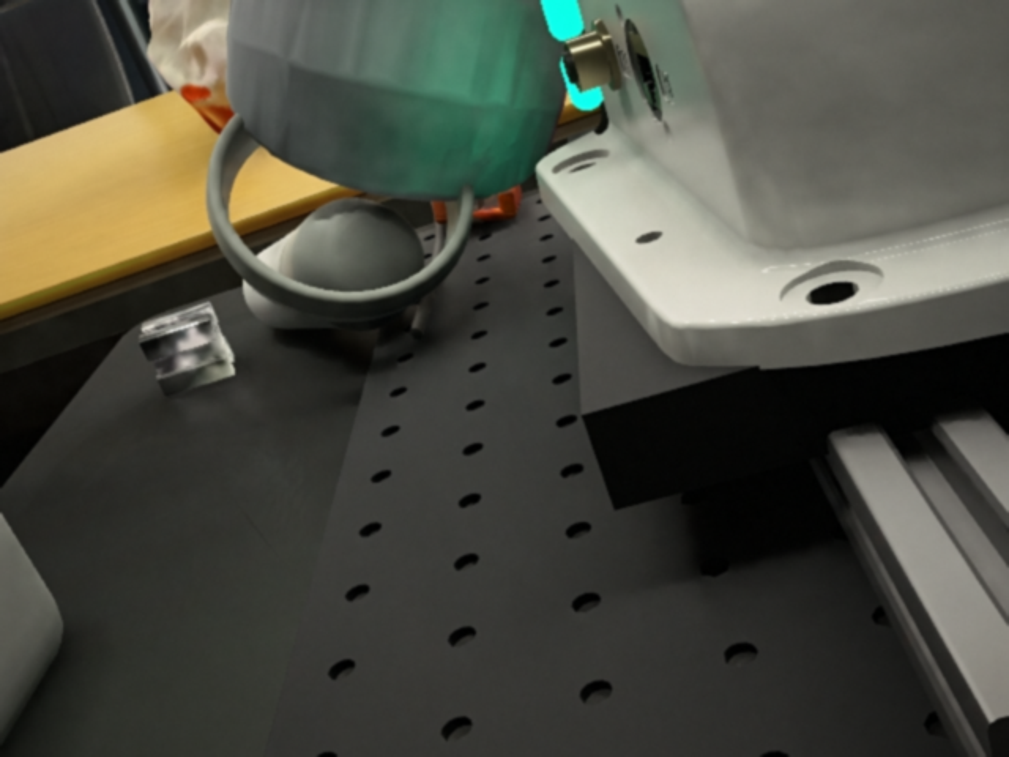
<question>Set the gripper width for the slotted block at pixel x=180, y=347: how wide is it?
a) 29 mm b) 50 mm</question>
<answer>a</answer>
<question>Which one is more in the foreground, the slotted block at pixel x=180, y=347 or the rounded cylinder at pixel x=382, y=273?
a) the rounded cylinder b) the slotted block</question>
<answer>a</answer>
